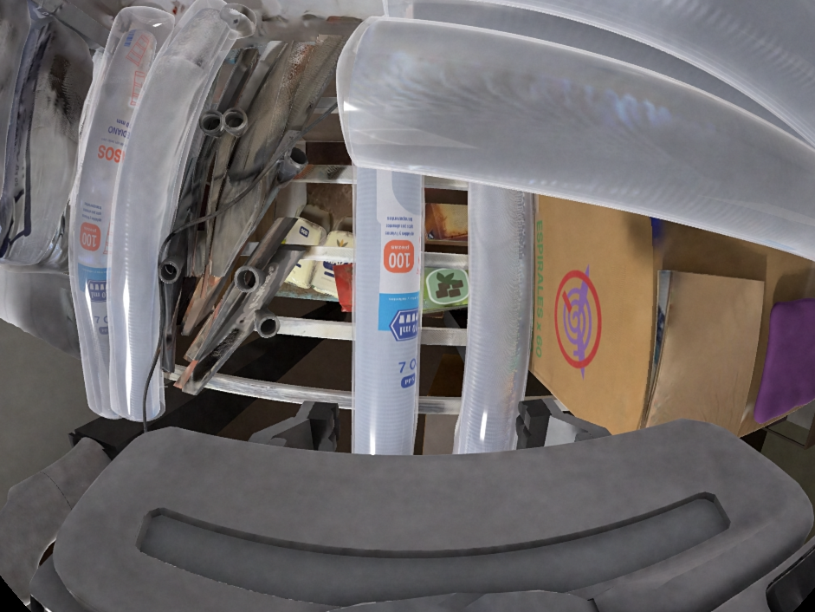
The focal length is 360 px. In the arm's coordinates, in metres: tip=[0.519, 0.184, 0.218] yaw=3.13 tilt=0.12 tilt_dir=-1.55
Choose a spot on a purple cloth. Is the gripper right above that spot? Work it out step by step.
Purple cloth: at (797, 367)
Going straight down, the gripper lands at: (419, 323)
Gap right in the image ≈ 0.302 m
Gap up in the image ≈ -0.018 m
Image right, in the arm's axes = (cos(yaw), sin(yaw)) = (cos(3.13), sin(3.13)) = (-1.000, 0.012)
Image up, in the arm's axes = (-sin(yaw), cos(yaw)) = (-0.012, -1.000)
Move = gap right * image right + gap up * image up = 0.302 * (-1.000, 0.012) + (-0.018) * (-0.012, -1.000) = (-0.302, 0.022) m
Target = tip + move = (0.519, 0.184) + (-0.302, 0.022) = (0.217, 0.206) m
Length of the move = sqrt((-0.302)^2 + 0.022^2) = 0.303 m
Lined up (within 0.02 m)? 0.303 >= 0.02, so no
